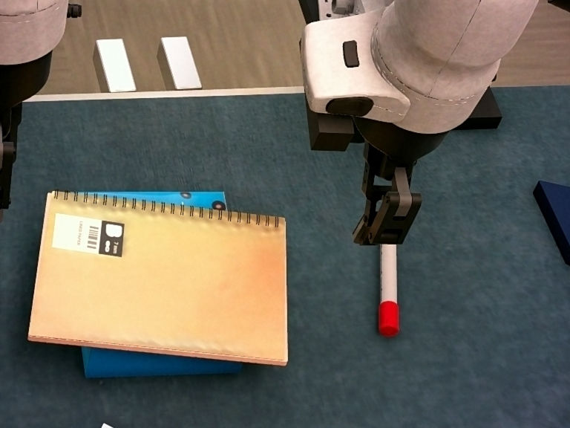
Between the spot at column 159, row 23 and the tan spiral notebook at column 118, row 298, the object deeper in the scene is the spot at column 159, row 23.
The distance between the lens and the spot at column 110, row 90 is 1.57 m.
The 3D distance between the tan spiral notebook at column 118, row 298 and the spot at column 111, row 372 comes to 0.07 m.
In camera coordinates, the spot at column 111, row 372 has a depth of 1.30 m.
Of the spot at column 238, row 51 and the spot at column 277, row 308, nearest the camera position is the spot at column 277, row 308.
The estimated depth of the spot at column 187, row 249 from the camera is 1.34 m.
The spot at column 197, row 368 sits 1.32 m from the camera.
